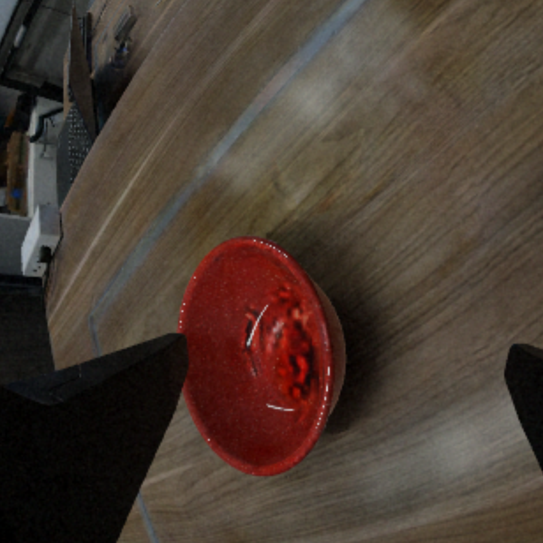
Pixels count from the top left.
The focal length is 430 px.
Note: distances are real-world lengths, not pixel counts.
Any idea how far point (237,136) is from point (348,226)?
approximately 15.7 centimeters
Any idea how far the red bowl at pixel (237,360) is from point (538,228)?
approximately 24.9 centimeters
Any idea how far point (533,2) is from the white box at pixel (41,228)?
approximately 76.4 centimeters
Any idea how far point (111,245) is from point (281,489)?
approximately 38.8 centimeters
closer one? point (237,136) / the white box at pixel (41,228)
point (237,136)
Estimate the camera's range to the red bowl at pixel (237,360).
approximately 35.2 centimeters
Which is nearest the camera out of point (538,455) and point (348,226)?
point (538,455)
